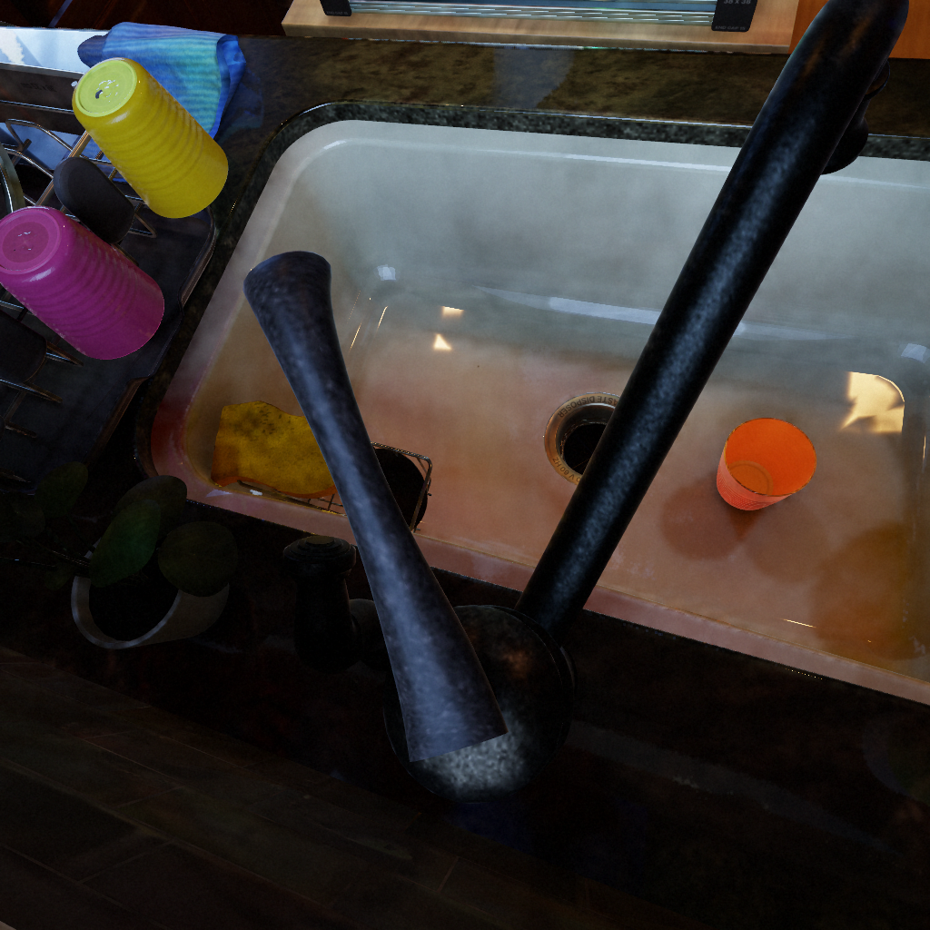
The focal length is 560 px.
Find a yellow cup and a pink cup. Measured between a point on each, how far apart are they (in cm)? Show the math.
Yellow cup: pixel (156, 123), depth ≈ 38.9 cm
Pink cup: pixel (119, 294), depth ≈ 38.1 cm
Offset across the image ≈ 12.3 cm
Depth offset = 38.9 − 38.1 = 0.8 cm
Total distance = √(offset across the image² + depth offset²) = √(12.3² + 0.8²) = 12.3 cm
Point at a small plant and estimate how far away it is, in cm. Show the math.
Position in the image: (143, 604)
Opposite edges: (100, 647), (123, 495)
Apparent size = √((123 − 100)² + (647 − 495)²) = 154 px
Real size ≈ 9.1 cm
Depth = focal length × real size ÷ apparent size = 560 × 9.1 ÷ 154 = 33.1 cm
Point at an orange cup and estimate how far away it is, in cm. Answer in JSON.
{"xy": [760, 480], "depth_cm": 58.0}
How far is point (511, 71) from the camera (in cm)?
52.2
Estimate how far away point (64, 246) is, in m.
0.341
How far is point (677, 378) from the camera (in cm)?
16.5
